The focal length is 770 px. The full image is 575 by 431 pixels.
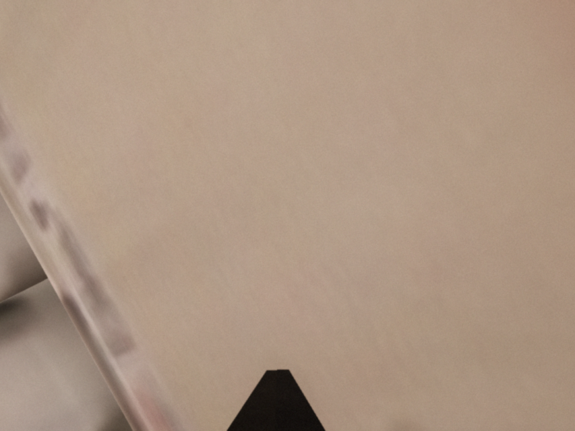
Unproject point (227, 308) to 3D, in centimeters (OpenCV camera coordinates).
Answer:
(-1.1, 1.7, 14.1)

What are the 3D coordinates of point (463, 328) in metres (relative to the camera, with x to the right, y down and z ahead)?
(0.021, 0.014, 0.093)

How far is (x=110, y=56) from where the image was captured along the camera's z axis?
0.437 feet

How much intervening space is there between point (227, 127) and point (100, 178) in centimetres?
5.5

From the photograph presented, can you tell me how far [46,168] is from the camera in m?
0.183

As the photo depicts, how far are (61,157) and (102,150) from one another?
0.92 inches

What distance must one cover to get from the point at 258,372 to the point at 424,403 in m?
0.044

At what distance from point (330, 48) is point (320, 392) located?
0.062 meters

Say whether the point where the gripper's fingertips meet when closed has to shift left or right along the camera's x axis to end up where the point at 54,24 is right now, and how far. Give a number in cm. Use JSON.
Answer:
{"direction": "left", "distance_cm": 4.3}

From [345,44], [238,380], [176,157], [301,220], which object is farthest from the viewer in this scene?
[238,380]

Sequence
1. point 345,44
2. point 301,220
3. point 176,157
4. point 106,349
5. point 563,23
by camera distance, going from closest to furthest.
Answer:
1. point 563,23
2. point 345,44
3. point 301,220
4. point 176,157
5. point 106,349

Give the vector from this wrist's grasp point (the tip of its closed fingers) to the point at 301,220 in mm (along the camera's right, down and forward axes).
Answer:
(3, -21, 10)

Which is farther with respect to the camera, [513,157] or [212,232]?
[212,232]

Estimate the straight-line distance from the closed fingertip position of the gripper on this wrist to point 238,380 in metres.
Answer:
0.053

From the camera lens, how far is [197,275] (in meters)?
0.144

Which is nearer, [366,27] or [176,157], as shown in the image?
[366,27]

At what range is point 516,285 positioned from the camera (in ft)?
0.274

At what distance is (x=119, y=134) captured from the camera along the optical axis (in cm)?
14.4

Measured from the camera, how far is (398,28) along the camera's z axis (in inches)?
3.18

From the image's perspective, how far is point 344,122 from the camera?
94mm

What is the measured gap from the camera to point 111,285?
0.184 metres

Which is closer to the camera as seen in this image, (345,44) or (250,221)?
(345,44)

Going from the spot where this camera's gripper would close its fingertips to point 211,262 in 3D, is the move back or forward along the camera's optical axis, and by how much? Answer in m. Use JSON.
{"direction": "forward", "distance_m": 0.038}

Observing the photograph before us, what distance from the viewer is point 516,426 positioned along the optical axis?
0.307ft

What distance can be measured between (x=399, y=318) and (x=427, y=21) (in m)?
0.042

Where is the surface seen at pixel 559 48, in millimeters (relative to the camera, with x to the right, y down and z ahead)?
(24, -15, 67)
